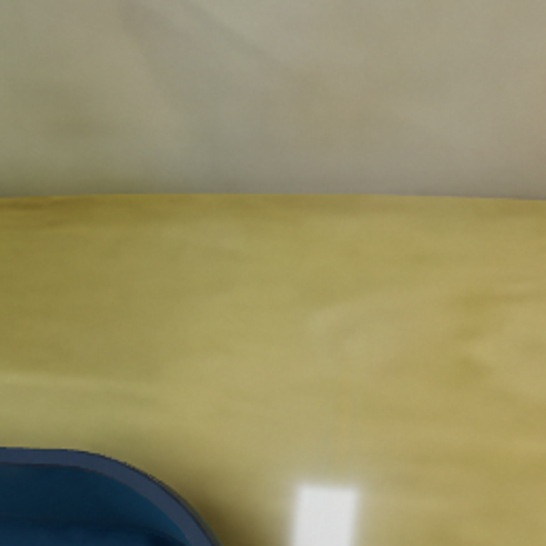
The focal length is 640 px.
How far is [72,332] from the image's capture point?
240 mm

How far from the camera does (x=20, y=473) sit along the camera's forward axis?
0.164 metres

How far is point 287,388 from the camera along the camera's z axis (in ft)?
0.708

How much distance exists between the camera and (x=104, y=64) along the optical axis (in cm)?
18.6

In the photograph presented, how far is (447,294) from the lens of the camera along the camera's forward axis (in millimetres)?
221

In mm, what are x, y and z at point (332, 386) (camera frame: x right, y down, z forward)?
(20, 38, 213)

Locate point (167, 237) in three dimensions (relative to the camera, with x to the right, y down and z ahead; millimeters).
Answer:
(-42, -14, 252)

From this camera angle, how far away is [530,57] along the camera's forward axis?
0.527 feet

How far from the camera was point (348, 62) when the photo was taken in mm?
174

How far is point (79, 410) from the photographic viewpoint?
22.5 centimetres

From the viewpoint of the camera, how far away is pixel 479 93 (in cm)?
18.1

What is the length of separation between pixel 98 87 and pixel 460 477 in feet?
0.568

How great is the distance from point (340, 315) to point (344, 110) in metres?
0.072

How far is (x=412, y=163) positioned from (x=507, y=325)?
6.6 cm

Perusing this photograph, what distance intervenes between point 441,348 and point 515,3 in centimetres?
11.6

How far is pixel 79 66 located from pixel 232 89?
1.96 inches

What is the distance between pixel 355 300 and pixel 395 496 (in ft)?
0.231

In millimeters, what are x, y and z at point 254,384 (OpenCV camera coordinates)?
(-6, 39, 218)
